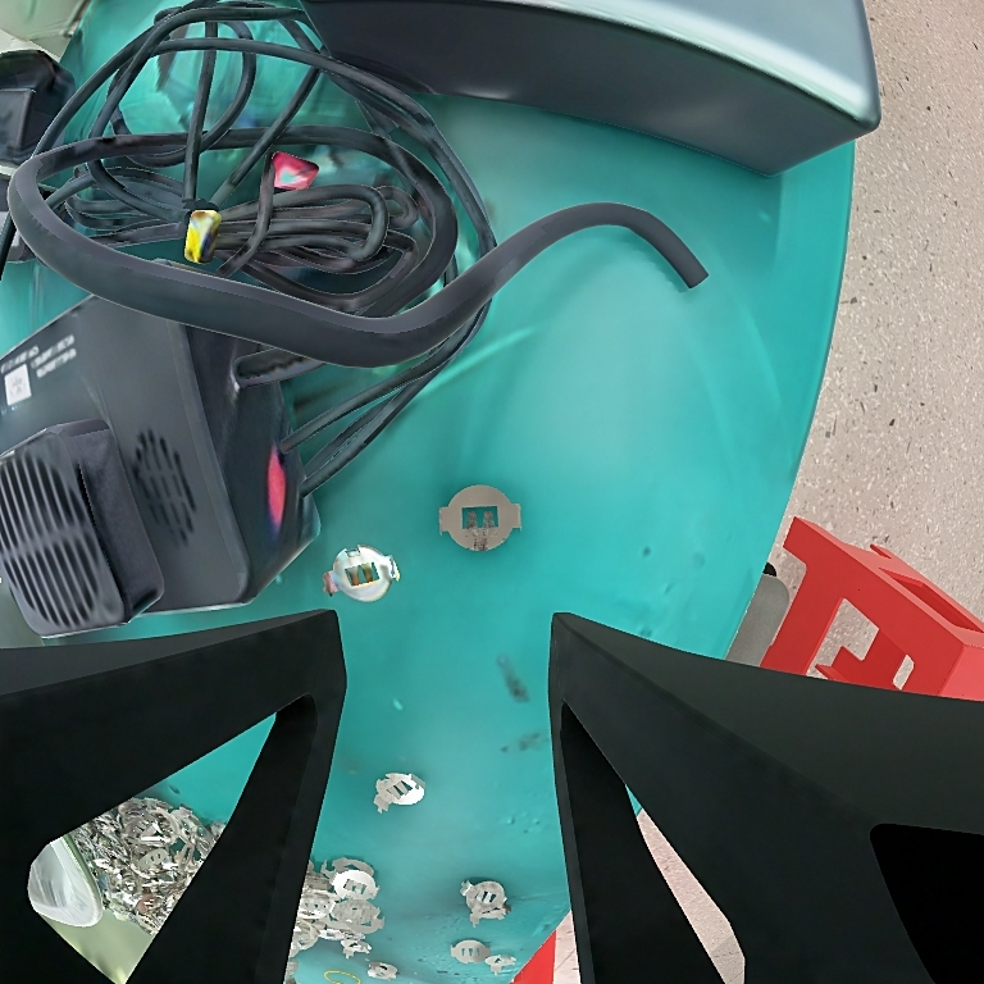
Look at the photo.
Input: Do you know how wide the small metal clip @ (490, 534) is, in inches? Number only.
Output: 0.8
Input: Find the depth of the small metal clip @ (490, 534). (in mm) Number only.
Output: 127
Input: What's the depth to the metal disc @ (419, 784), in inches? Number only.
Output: 6.1
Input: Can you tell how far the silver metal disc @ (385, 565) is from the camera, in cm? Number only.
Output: 13.8
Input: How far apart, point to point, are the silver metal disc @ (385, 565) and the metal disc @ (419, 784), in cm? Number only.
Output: 8.5
